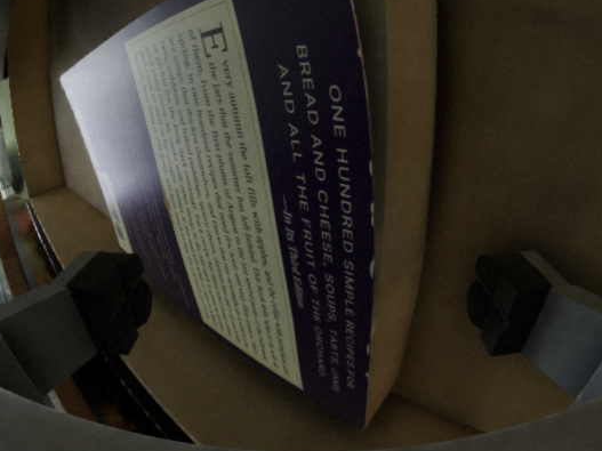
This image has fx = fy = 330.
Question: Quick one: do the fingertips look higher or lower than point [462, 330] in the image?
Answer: In the image, the fingertips appear higher than point [462, 330].

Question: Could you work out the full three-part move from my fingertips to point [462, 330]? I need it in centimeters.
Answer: It needs 4.8 centimetres to the right, 2.8 centimetres down and 1.0 centimetres forward.

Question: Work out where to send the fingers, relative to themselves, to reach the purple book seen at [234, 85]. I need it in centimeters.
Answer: 1.6 centimetres to the left, 4.1 centimetres up and 1.0 centimetres forward, relative to the hand.

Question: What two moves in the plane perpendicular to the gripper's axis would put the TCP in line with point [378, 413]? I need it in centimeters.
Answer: The move is 2.7 centimetres to the right and 7.3 centimetres down.

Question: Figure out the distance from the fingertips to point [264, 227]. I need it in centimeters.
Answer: Close to 1.8 centimetres.

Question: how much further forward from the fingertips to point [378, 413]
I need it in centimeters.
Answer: 1.0 centimetres.

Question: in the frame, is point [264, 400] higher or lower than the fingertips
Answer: Point [264, 400] is lower in the frame.

